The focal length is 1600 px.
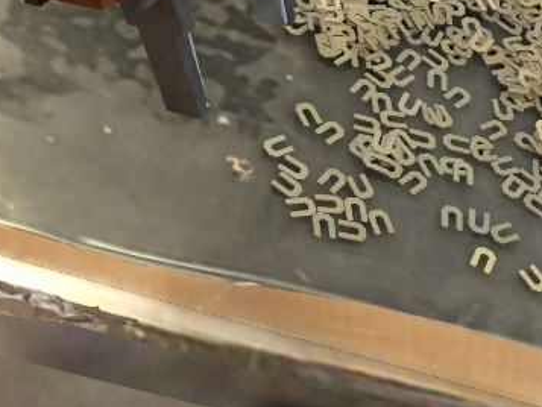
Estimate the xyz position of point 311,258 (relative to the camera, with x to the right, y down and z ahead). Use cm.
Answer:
(1.6, 2.2, 62.3)

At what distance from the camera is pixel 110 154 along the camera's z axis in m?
0.624

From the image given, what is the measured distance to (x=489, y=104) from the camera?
27.70 inches

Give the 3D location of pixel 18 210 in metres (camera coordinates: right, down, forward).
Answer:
(-0.094, 0.003, 0.596)

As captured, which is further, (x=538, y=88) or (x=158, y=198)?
(x=538, y=88)

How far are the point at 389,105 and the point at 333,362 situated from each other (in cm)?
13.6

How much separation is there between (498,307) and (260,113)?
126mm

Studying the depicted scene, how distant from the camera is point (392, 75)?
0.694 meters

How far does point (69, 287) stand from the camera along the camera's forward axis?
0.582 metres

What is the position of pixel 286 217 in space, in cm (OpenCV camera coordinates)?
(0.6, 0.6, 63.1)

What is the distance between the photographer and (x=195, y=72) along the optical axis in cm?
57.1

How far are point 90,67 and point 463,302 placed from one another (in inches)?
6.99

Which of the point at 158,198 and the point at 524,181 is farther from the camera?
the point at 524,181

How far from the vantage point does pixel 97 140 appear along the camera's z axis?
627 millimetres

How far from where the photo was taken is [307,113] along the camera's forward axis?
0.668 m

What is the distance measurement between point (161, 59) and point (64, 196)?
73mm

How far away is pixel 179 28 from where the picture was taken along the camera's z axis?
1.802 ft

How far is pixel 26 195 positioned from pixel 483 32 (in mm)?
239

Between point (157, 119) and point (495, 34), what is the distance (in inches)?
7.06

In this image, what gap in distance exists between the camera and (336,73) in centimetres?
68.7
